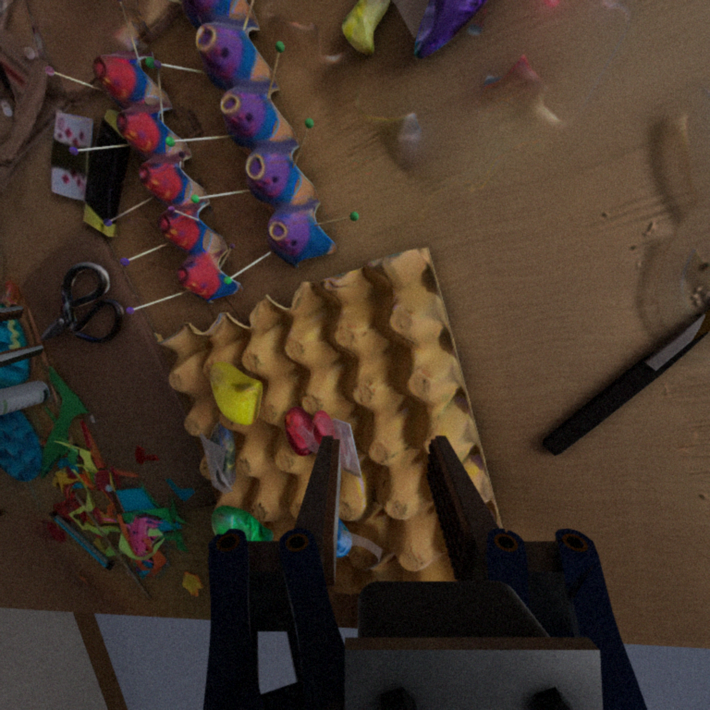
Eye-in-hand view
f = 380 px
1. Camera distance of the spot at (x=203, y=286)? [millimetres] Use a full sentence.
The range from the camera to the spot at (x=203, y=286) is 355 millimetres.
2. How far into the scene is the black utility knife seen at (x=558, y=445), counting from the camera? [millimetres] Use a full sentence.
Measured from the camera, the black utility knife seen at (x=558, y=445) is 292 millimetres away.
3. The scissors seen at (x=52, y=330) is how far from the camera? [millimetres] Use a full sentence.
Relative to the camera, the scissors seen at (x=52, y=330) sits at a depth of 479 millimetres.
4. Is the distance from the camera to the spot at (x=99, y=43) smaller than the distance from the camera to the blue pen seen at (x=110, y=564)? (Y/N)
Y
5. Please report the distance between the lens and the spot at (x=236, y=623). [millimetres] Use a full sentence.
Along the camera's viewing axis, the spot at (x=236, y=623) is 80 millimetres out.
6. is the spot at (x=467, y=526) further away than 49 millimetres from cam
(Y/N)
Y
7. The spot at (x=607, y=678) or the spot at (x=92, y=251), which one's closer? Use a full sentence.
When the spot at (x=92, y=251) and the spot at (x=607, y=678) are compared by distance to the camera, the closer is the spot at (x=607, y=678).
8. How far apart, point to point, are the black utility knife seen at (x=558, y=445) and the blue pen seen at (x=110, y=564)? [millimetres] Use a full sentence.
The black utility knife seen at (x=558, y=445) and the blue pen seen at (x=110, y=564) are 647 millimetres apart.
